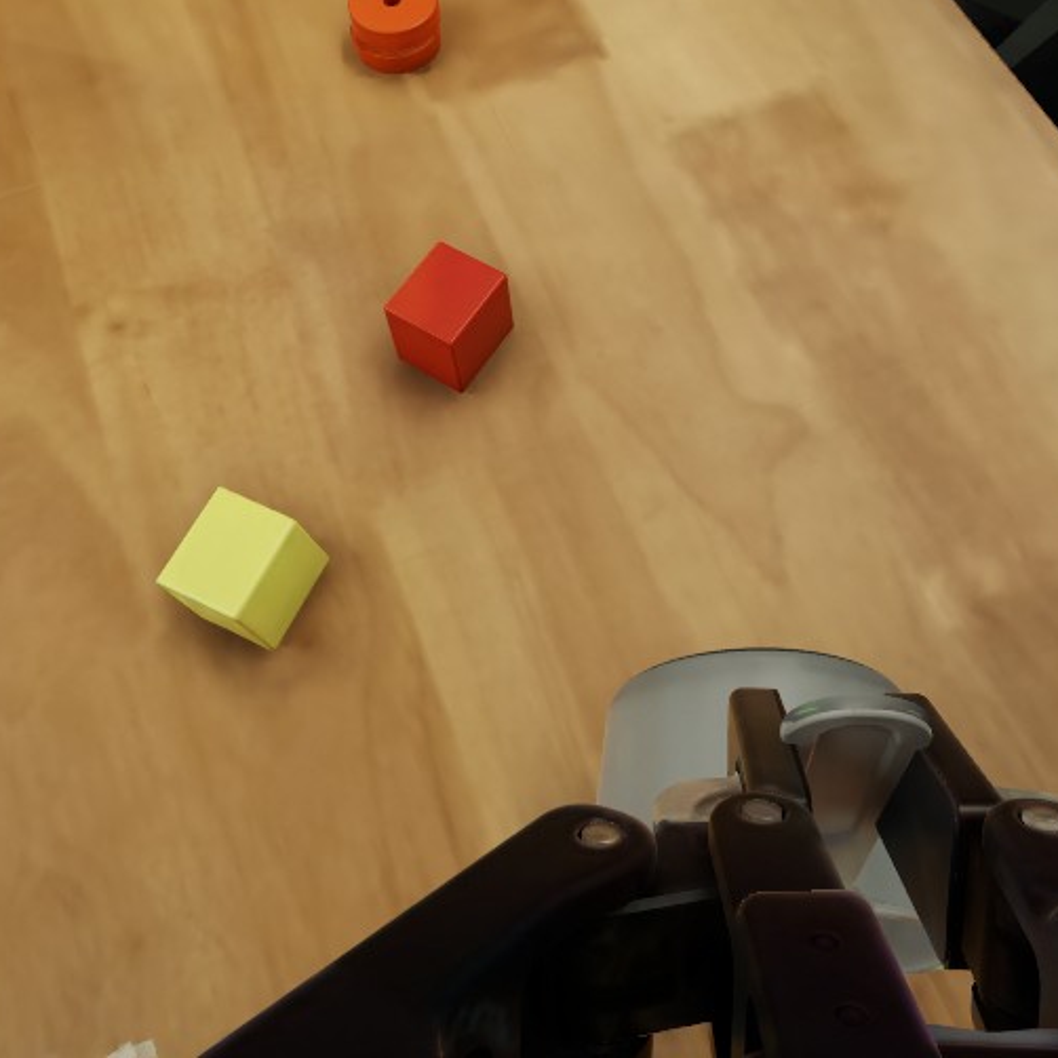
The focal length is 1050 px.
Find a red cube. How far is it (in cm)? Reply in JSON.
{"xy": [460, 302], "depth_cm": 34.5}
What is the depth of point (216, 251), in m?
0.40
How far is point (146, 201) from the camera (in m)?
0.41
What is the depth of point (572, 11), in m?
0.45
